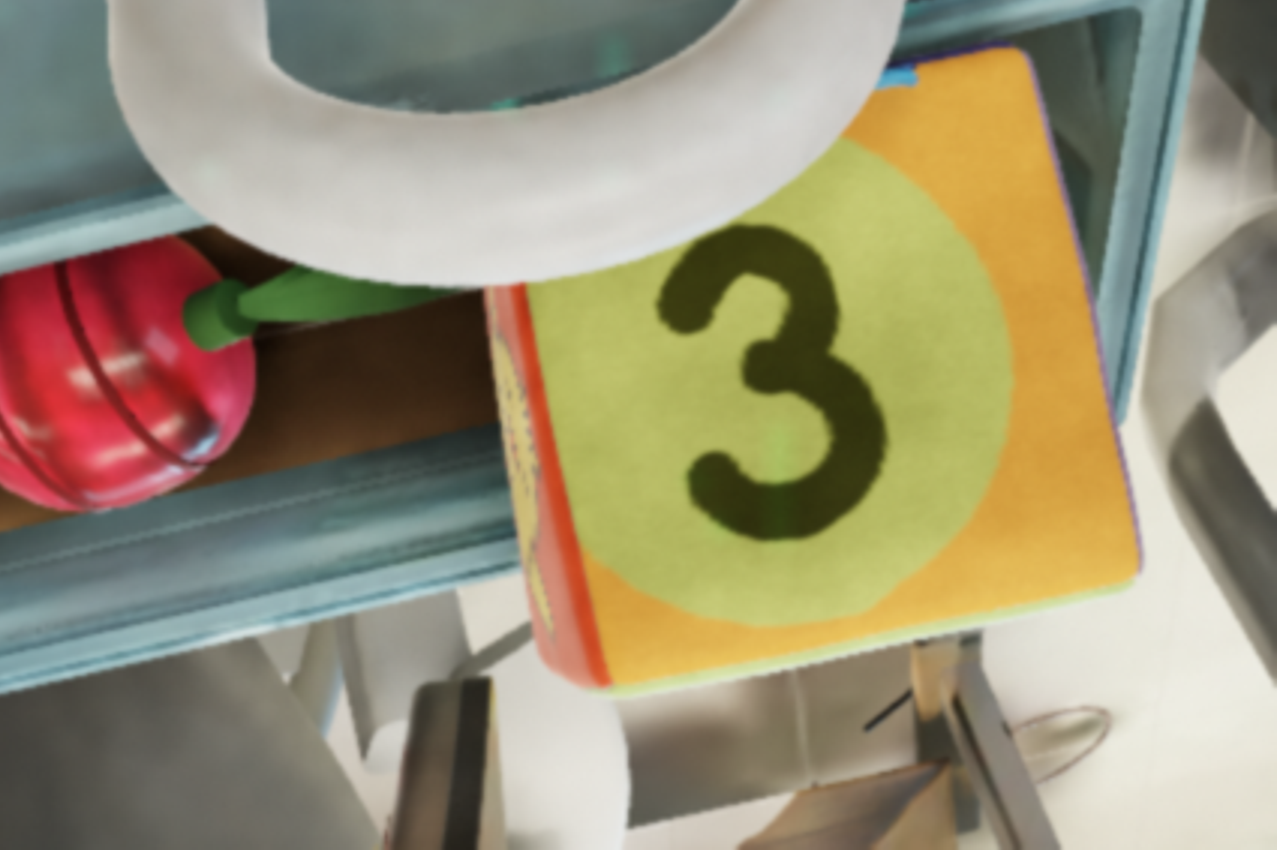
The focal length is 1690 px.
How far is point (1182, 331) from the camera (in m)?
0.768
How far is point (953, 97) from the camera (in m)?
0.225
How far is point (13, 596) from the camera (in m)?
0.309
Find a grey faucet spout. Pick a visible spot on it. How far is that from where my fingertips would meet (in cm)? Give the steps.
Where the fingertips would meet: pixel (898, 693), depth ≈ 16.5 cm
Grey faucet spout: pixel (770, 127), depth ≈ 18.5 cm
Forward = object depth − fingertip depth = 18.5 − 16.5 = 2.0 cm
Right of the fingertips ≈ -0.9 cm
Down from the fingertips ≈ -5.8 cm
Distance = √(forward² + right² + down²) = √(2.0² + (-0.9)² + (-5.8)²) = 6.2 cm
